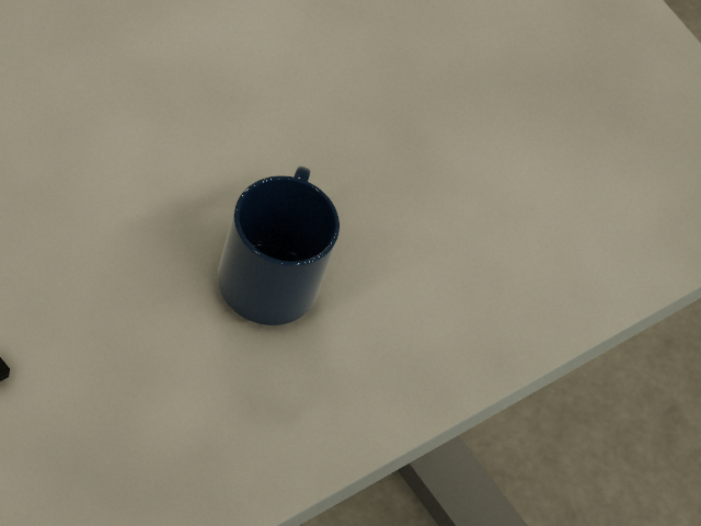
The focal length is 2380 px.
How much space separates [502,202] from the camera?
1.947 m

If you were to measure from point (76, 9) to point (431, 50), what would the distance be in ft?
0.985

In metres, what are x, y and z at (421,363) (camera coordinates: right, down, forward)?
(0.055, 0.078, 1.849)

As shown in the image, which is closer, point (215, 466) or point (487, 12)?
point (215, 466)

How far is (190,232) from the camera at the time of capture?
1.872 meters

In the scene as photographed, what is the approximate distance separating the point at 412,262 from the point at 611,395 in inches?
34.68

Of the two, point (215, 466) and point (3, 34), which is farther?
point (3, 34)

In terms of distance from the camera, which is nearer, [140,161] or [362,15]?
[140,161]

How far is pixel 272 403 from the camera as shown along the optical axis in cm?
180.5

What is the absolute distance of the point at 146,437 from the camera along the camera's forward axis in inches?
69.64

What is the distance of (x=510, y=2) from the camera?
6.764ft

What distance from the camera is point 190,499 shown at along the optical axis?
174.9 centimetres

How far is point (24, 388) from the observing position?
1771mm

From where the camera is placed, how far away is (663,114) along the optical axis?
2.028m

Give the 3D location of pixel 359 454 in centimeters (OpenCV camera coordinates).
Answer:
(0.7, 14.4, 179.6)

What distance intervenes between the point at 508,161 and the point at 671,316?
882 millimetres

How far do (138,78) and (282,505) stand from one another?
39.6cm
